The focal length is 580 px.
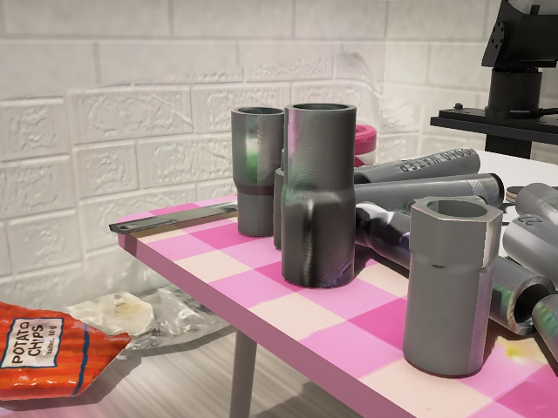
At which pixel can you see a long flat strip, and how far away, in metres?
(226, 208), 0.407 metres

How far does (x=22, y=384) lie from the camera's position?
63.2 cm

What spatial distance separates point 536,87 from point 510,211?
0.385 metres

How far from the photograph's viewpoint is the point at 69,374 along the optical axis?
0.652m

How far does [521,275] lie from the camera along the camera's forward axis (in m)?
0.239

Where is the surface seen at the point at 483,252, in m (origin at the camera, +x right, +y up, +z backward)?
(0.071, -0.015, -0.201)

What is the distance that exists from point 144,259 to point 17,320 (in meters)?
0.438

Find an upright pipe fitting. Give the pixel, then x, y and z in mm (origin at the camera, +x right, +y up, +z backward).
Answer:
(432, 320), at (56, -41, -211)

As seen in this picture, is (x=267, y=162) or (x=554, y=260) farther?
(x=267, y=162)

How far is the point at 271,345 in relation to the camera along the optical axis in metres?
0.259

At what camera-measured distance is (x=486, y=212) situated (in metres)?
0.213

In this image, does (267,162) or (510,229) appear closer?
(510,229)

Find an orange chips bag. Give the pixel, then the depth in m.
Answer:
(46,350), 0.675 m

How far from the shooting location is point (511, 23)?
0.702m

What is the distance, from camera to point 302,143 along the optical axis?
27.4 centimetres

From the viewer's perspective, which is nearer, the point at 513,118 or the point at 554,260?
the point at 554,260

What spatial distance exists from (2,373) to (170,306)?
271 millimetres

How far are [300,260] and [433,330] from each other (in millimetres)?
92

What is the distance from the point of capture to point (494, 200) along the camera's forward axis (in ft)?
1.346

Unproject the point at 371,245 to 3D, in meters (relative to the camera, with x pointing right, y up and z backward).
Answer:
(0.052, -0.020, -0.325)
